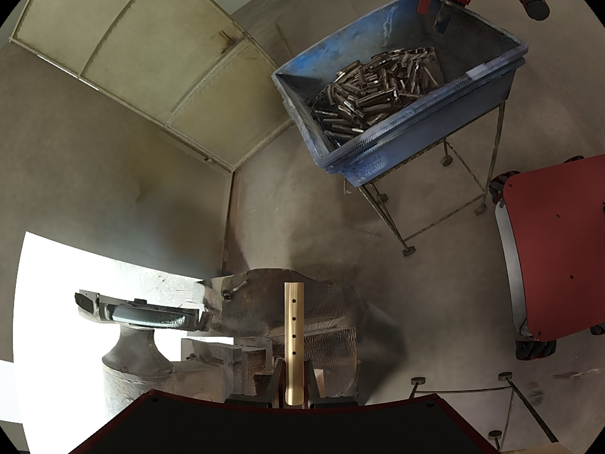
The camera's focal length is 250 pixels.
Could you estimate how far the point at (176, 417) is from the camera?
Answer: 3.2 inches
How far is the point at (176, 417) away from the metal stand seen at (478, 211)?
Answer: 45.2 inches
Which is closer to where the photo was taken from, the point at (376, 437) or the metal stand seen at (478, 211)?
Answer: the point at (376, 437)
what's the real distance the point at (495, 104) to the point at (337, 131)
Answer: 14.0 inches
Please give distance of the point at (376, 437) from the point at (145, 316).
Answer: 16.4 inches
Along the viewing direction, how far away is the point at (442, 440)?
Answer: 2.5 inches
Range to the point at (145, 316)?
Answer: 13.9 inches
